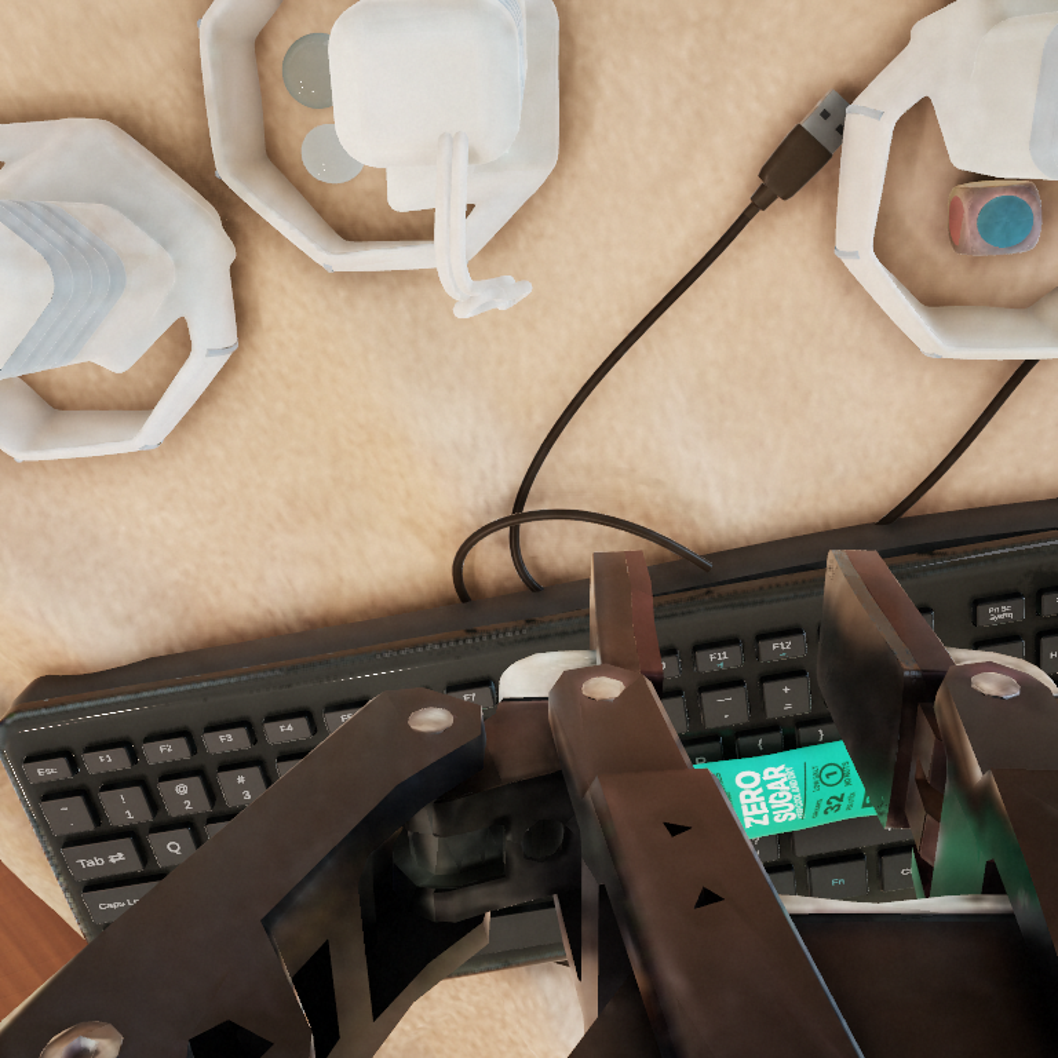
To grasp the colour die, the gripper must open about 2.5 cm.
